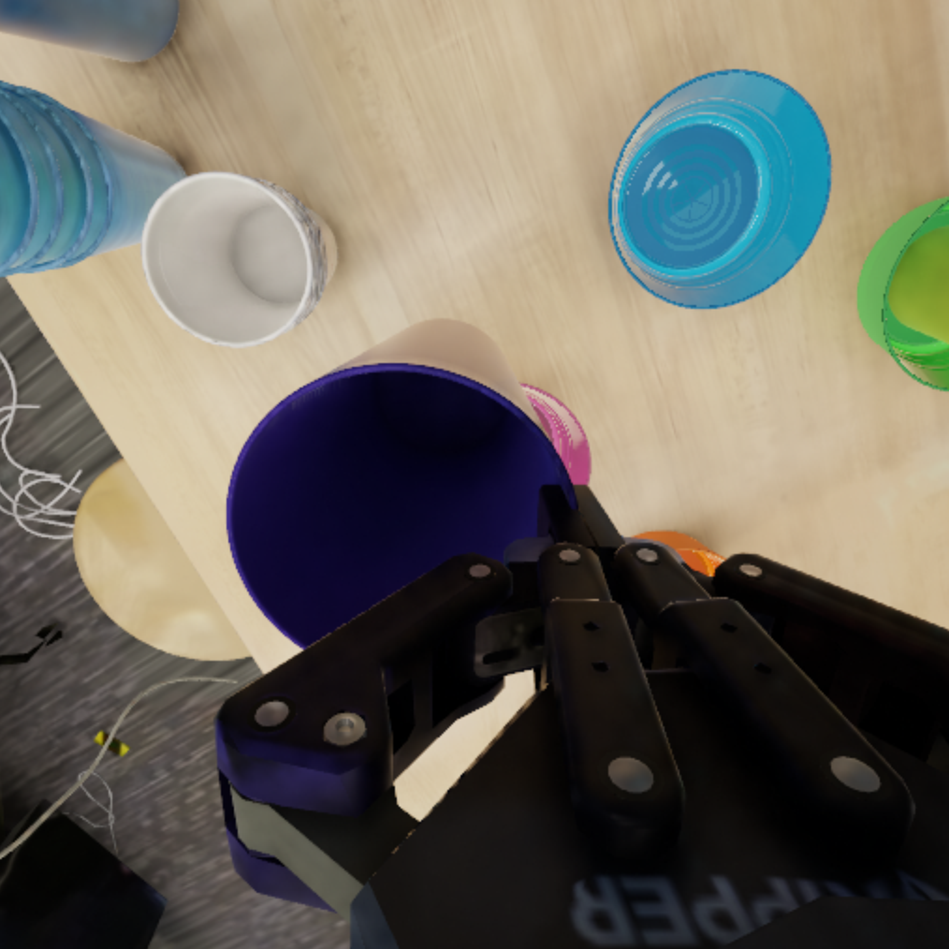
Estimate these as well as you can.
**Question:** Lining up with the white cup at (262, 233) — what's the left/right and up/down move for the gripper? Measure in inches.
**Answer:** Approximately 5.3 inches left and 2.6 inches up.

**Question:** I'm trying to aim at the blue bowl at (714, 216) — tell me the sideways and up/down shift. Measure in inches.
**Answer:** Go 5.4 inches right and 3.0 inches up.

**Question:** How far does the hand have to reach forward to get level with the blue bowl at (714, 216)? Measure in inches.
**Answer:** Approx. 10.2 inches.

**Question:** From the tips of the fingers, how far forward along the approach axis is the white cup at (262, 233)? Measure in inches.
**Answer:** 9.6 inches in the pointing direction.

